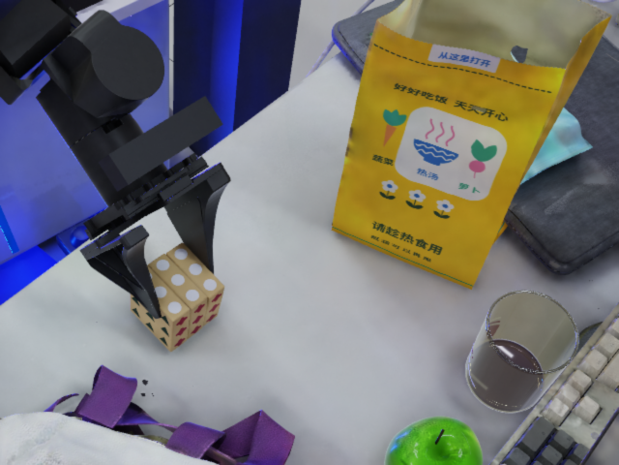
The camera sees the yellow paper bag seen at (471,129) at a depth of 31.5 inches.
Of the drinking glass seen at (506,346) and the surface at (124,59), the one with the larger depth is the drinking glass seen at (506,346).
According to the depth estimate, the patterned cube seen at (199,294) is 32.7 inches from the camera.
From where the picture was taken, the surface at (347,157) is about 34.0 inches away.
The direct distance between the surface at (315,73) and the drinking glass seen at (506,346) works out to 14.8 inches.
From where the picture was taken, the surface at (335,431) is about 33.2 inches away.
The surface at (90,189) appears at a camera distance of 62.2 inches.
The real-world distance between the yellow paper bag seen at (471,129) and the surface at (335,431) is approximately 11.1 inches.
